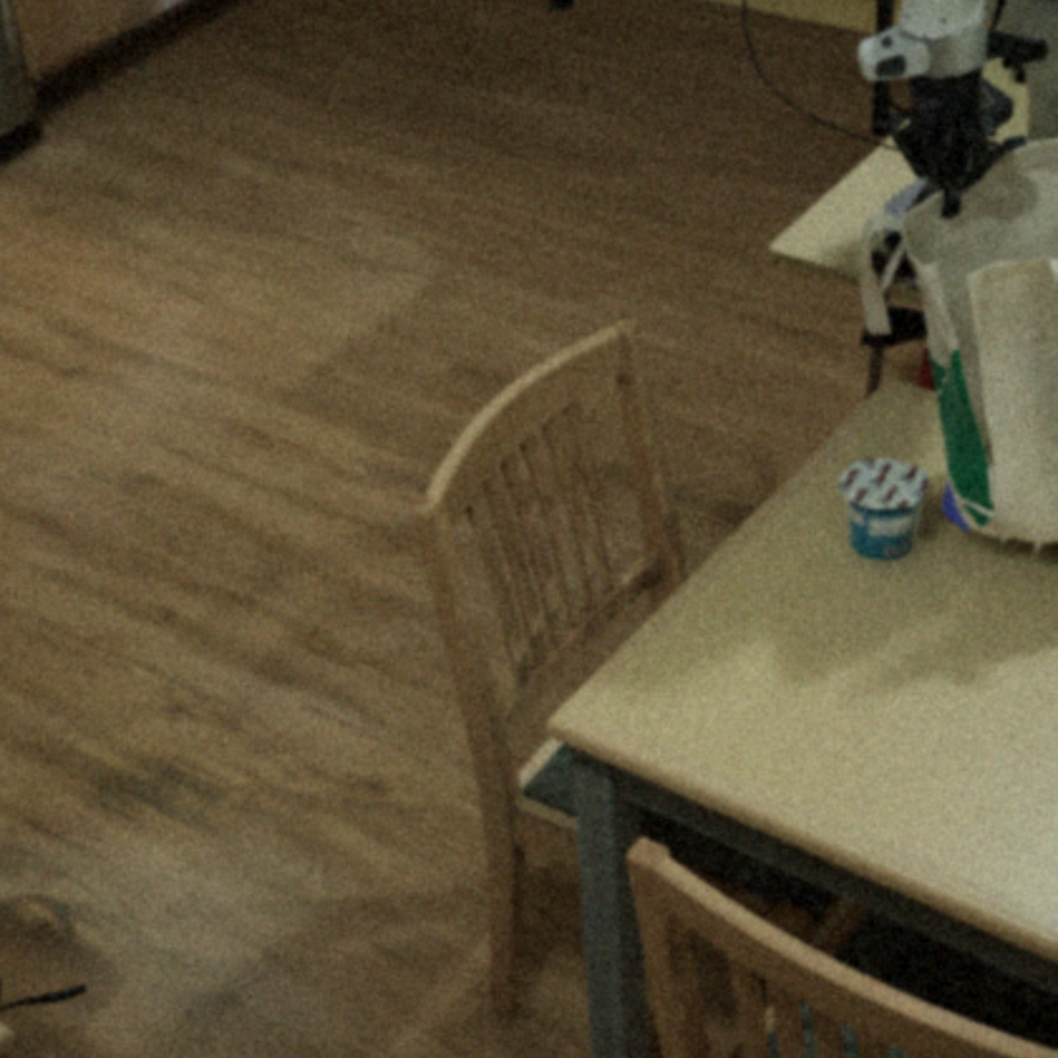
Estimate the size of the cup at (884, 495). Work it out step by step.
True span ≈ 11.4 cm
Endpoints: (884, 458), (884, 558)
Apparent span = 558 - 458 = 100 px
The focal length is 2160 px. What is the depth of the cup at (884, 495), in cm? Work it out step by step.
Depth = focal length × true span / apparent span = 2160 × 11.4 / 100 = 246.2 cm
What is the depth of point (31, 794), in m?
3.45
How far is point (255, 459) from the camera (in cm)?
412.1
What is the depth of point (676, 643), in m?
2.37
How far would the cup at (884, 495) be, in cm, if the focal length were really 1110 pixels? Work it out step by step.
Depth = focal length × true span / apparent span = 1110 × 11.4 / 100 = 126.5 cm
